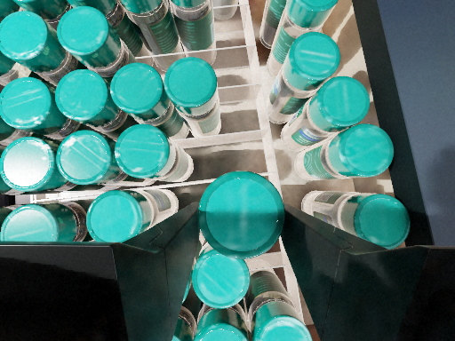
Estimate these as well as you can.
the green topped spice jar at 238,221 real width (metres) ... 0.041
